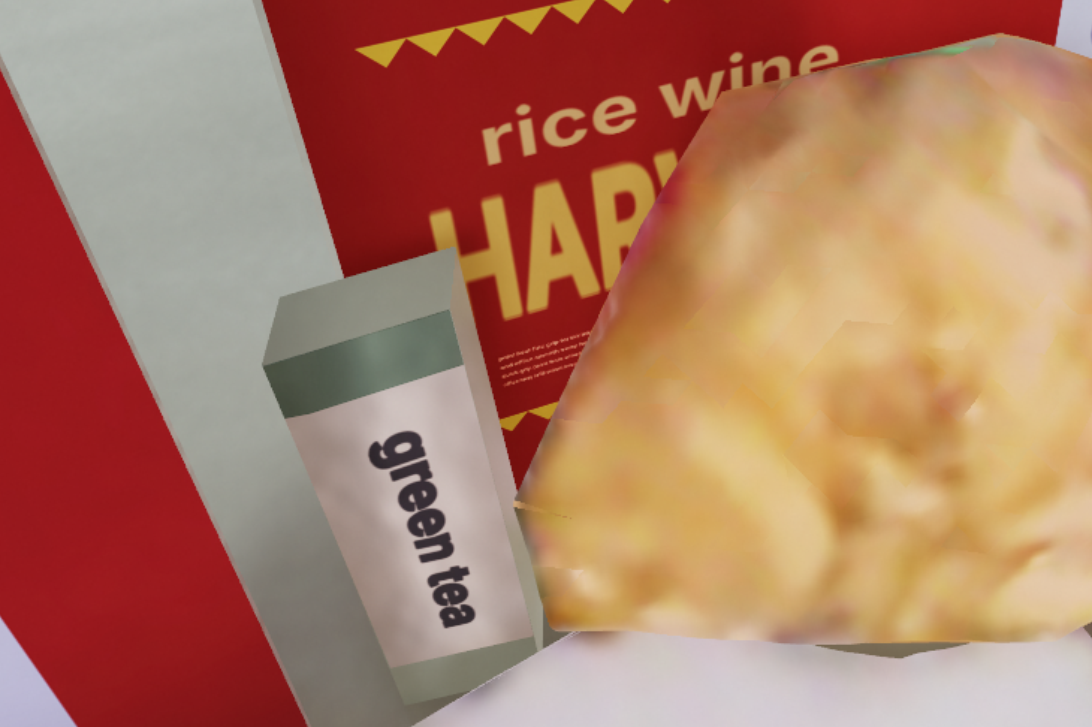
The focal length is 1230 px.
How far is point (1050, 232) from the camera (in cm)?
31.5
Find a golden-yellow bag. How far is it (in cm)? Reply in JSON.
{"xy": [1086, 383], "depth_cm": 30.2}
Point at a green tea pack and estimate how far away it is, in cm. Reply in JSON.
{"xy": [471, 614], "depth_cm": 34.7}
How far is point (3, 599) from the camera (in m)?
0.202
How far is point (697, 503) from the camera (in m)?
0.294
